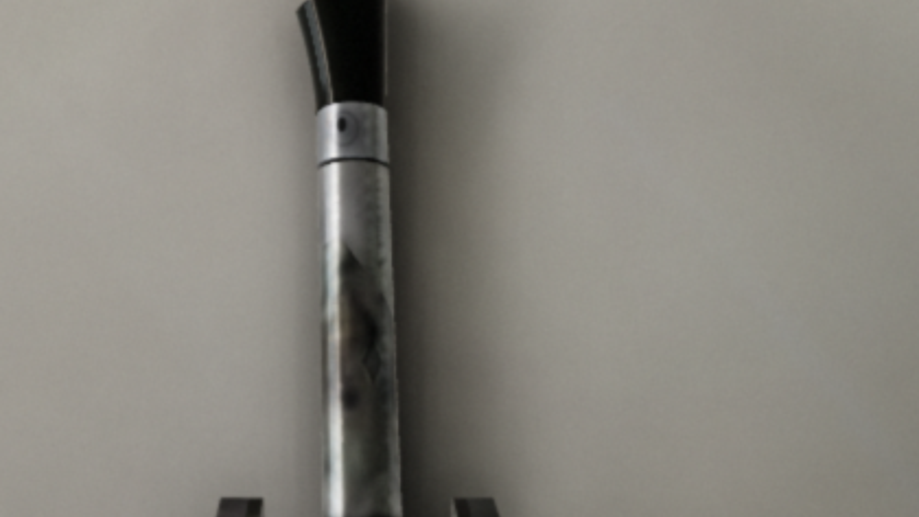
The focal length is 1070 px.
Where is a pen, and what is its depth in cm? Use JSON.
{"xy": [355, 441], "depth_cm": 20.5}
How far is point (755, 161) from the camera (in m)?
0.243
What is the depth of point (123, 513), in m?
0.216
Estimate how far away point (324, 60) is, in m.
0.234
